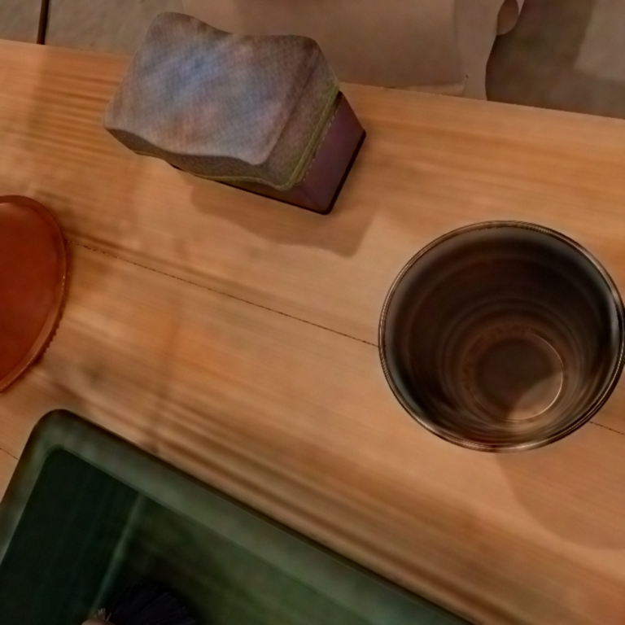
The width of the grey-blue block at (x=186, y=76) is 3.0 inches.
